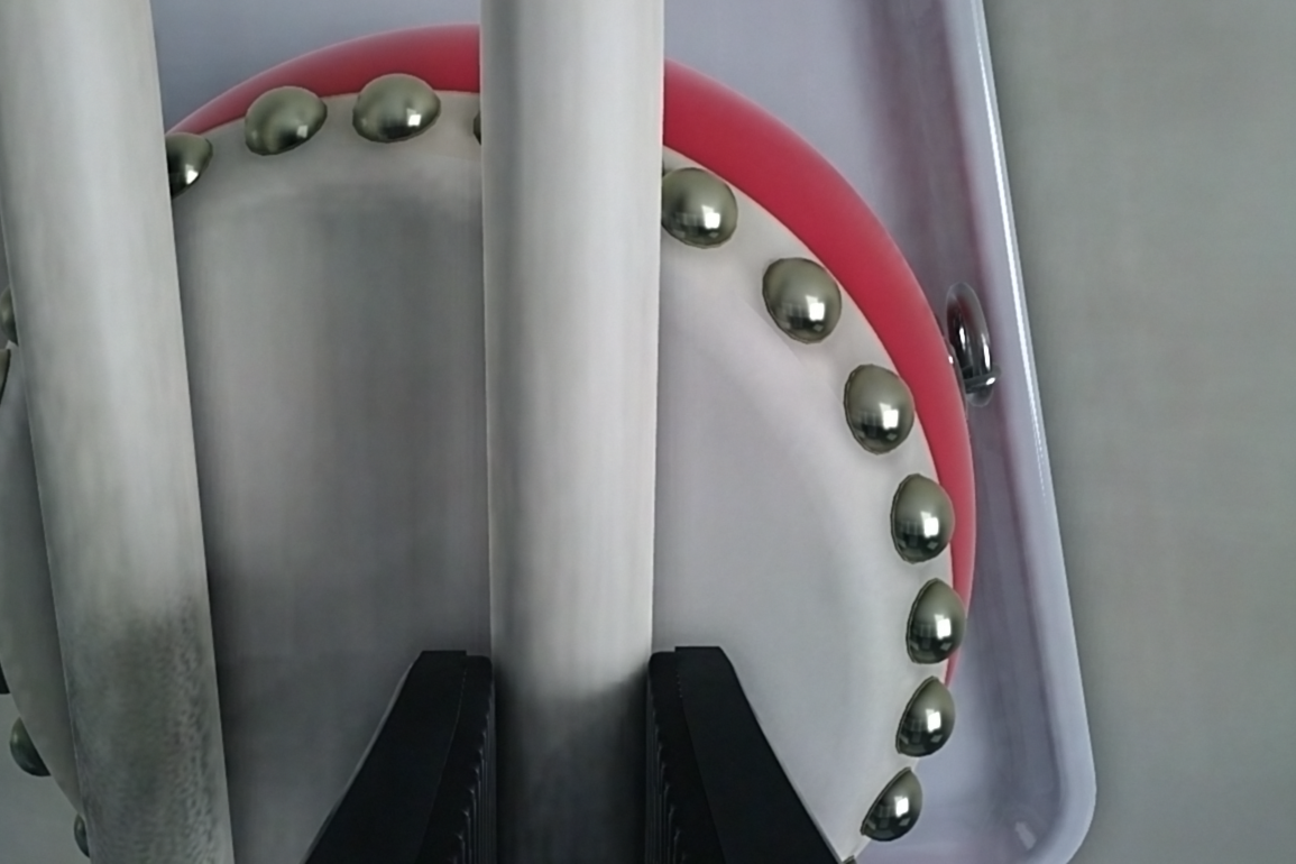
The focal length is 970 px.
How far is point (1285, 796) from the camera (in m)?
0.21
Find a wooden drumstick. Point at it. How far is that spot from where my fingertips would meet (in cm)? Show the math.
Where the fingertips would meet: at (570, 743), depth ≈ 8.8 cm
Wooden drumstick: at (552, 468), depth ≈ 7.6 cm
Ahead = object depth - fingertip depth = 7.6 - 8.8 = -1.2 cm
Right of the fingertips ≈ -0.1 cm
Down from the fingertips ≈ -2.7 cm
Total distance = √(ahead² + right² + down²) = √((-1.2)² + (-0.1)² + (-2.7)²) = 3.0 cm
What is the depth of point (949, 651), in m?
0.10
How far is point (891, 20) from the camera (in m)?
0.18
